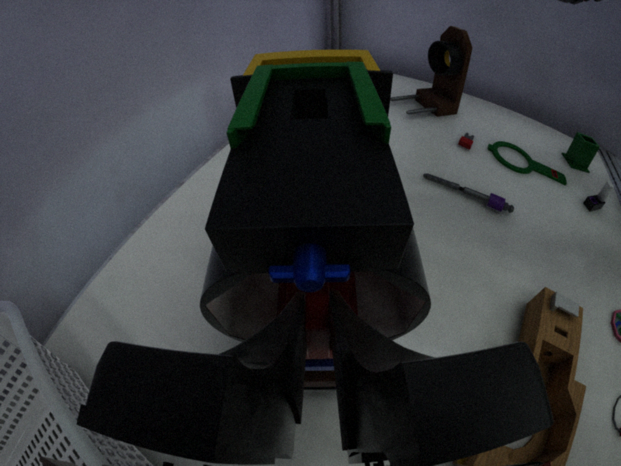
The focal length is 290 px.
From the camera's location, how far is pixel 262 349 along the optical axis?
3.00 inches

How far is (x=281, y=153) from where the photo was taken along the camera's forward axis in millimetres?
94

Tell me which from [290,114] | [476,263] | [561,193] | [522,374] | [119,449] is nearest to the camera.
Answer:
[522,374]

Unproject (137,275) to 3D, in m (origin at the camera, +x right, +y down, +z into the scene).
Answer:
(-0.198, 0.049, 0.294)

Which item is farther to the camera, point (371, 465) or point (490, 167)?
point (490, 167)

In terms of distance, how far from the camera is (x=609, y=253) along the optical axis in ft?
0.89

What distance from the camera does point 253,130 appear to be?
10.5 cm

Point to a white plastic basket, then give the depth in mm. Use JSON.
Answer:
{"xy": [79, 440], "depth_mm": 93}

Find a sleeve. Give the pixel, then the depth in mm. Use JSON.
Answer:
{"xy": [585, 151], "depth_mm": 363}

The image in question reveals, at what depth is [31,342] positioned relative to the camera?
0.13m

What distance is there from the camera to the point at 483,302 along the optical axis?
0.26m

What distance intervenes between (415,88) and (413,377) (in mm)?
673

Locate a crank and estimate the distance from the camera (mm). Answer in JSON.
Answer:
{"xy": [594, 205], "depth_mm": 313}

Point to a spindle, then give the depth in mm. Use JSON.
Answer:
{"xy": [500, 205], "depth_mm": 318}

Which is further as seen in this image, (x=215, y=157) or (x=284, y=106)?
(x=215, y=157)

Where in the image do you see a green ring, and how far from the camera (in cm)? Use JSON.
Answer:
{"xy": [549, 174], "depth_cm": 37.2}

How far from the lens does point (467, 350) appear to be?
228 millimetres

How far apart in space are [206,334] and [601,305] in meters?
0.46

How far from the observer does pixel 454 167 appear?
38.7 centimetres

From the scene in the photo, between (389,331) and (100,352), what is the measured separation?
28.6 cm

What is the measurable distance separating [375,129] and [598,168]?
2.206 feet

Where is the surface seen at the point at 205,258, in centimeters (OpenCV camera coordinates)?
(-11.5, 2.8, 30.6)
